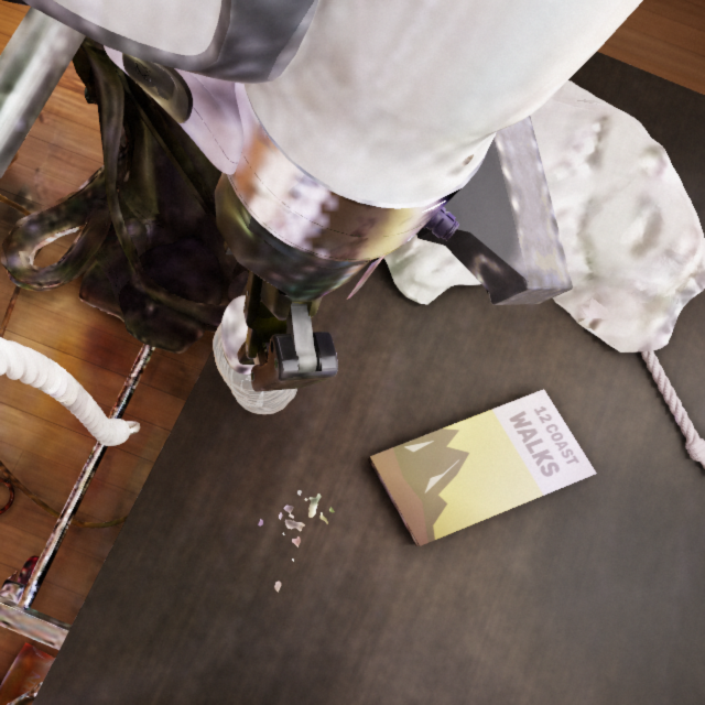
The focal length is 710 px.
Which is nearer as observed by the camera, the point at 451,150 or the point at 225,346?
the point at 451,150

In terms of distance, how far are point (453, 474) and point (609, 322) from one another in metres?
0.21

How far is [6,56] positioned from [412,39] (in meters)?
0.18

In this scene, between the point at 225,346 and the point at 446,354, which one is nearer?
the point at 225,346

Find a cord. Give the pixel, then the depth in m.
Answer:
(697, 455), 0.667 m

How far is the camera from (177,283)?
3.279ft

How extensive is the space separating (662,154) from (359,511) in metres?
0.43

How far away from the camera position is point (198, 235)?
1.04 m

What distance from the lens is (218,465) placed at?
25.30 inches

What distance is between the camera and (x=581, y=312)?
69.6 cm

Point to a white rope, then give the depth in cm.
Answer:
(24, 369), 28.0 cm

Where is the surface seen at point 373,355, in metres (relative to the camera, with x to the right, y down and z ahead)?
(0.020, 0.003, 0.678)

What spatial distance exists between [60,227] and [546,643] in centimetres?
90.3

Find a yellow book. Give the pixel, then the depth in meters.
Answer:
(454, 470), 0.636 meters

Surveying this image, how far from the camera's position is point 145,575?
616 millimetres

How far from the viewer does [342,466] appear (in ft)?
2.13

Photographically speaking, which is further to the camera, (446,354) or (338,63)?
(446,354)

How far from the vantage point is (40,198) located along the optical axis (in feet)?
3.83

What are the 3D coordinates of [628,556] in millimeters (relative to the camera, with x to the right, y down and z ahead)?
(251, 186, 650)

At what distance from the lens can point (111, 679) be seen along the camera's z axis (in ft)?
1.95
